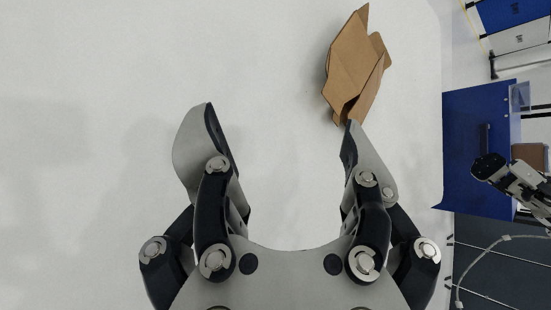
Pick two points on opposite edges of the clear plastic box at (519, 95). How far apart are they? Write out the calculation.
Physical span ≈ 8.9 cm
Edges: (519, 82), (520, 114)
Span in pixels = √((520 − 519)² + (114 − 82)²) = 32 px
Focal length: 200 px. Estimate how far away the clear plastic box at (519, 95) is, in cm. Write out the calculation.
Distance from the camera = focal length × physical span ÷ span in pixels = 200 × 8.9 ÷ 32 = 55.6 cm
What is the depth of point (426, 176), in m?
0.56
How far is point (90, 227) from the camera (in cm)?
13.5
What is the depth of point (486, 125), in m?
0.61
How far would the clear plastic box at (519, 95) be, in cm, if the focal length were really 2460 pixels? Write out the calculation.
Distance from the camera = focal length × physical span ÷ span in pixels = 2460 × 8.9 ÷ 32 = 684.2 cm
